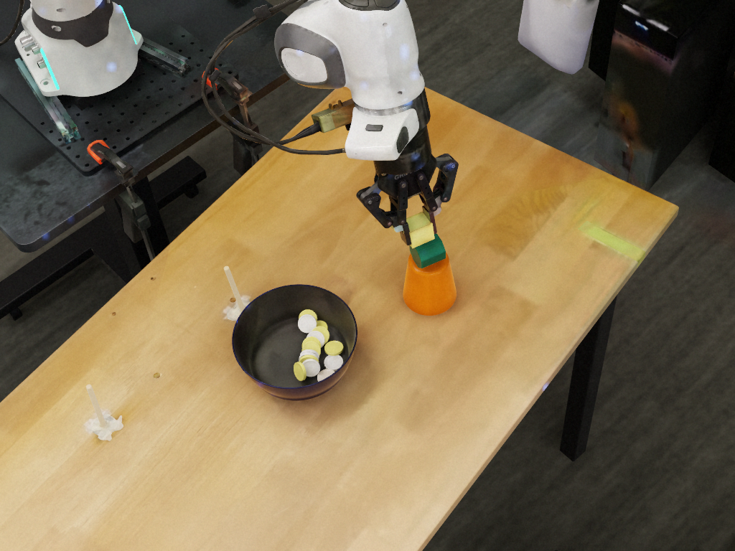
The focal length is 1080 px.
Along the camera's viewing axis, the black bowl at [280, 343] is 5 feet out.
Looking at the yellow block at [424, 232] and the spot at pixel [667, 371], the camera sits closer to the yellow block at [424, 232].
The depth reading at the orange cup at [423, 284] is 5 feet.
